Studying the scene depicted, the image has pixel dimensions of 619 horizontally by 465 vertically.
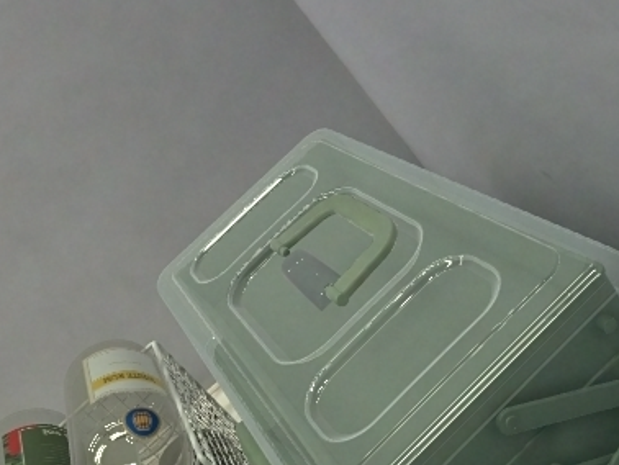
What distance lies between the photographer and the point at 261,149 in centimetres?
99.7

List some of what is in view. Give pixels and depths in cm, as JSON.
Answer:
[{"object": "pale green plastic bin", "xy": [501, 418], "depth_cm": 45.2}, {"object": "clear bottle", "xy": [121, 424], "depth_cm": 68.2}]

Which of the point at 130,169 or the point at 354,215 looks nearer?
the point at 354,215

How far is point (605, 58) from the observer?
493 mm

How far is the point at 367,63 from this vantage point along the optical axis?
0.919 meters

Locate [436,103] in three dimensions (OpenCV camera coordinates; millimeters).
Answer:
(111, -113, 836)

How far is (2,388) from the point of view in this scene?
0.983 meters

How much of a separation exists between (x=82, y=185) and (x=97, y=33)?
0.152 meters

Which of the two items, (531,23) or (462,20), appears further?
(462,20)

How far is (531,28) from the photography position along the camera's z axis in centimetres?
54.0

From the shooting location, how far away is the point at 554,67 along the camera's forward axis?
557 mm

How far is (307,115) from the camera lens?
100.3cm

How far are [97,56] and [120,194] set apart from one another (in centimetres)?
14.1

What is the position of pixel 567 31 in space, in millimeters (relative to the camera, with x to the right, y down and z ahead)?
(137, -107, 505)

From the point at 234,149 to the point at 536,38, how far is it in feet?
1.604

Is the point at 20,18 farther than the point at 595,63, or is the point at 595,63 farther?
the point at 20,18

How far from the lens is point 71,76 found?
91.4 centimetres

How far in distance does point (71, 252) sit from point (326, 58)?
0.332 m
